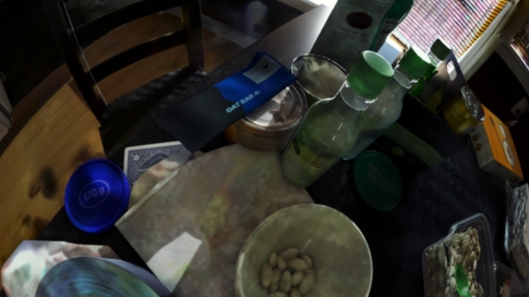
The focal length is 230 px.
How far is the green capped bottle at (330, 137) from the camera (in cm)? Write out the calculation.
Actual size ≈ 4.4 cm
Opposite edges: (304, 116), (347, 151)
Size in pixels = sqrt((347 - 304)^2 + (151 - 116)^2) = 55 px
Distance from the camera = focal length * actual size / size in pixels = 230 * 4.4 / 55 = 18.4 cm
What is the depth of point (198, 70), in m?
0.703
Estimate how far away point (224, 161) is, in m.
0.235
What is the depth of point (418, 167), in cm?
26.6
